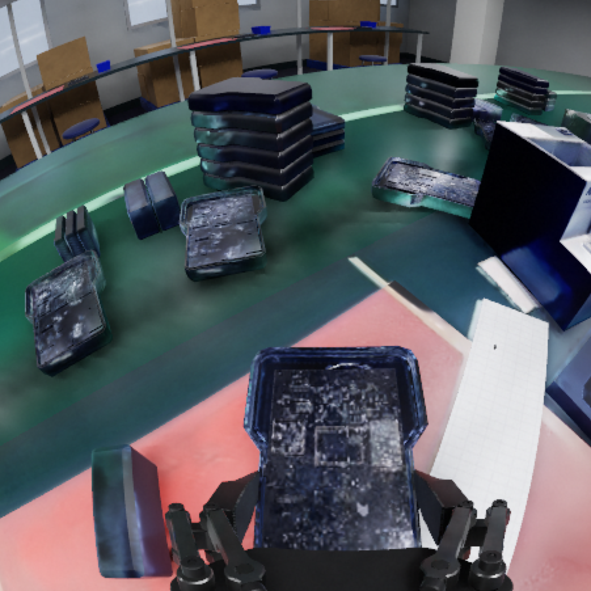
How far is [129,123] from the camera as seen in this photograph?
0.802 meters

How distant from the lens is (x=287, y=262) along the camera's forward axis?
0.365 metres

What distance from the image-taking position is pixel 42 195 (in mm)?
561

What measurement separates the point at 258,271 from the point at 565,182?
12.16 inches

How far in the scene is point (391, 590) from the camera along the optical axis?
0.067m

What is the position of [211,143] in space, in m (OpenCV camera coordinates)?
(-0.114, -0.199, 0.423)

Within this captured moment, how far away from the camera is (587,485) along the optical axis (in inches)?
6.70

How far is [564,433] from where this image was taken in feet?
0.670

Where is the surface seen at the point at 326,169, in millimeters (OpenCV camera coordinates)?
(46, -191, 505)

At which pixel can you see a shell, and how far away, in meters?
(252,169), 0.433 meters

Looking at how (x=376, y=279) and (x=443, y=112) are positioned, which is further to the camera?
(x=443, y=112)

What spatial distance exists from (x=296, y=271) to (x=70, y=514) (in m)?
0.306

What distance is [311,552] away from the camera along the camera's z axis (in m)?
0.088

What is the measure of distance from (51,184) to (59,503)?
65.1 centimetres

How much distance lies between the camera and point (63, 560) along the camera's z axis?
0.166 meters

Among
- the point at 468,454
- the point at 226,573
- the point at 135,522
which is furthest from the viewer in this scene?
the point at 468,454

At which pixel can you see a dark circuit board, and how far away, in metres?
[68,333], 0.290 metres

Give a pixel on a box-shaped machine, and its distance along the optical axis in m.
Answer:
[543,188], 0.253 m

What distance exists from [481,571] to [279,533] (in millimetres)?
115

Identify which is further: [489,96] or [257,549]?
[489,96]
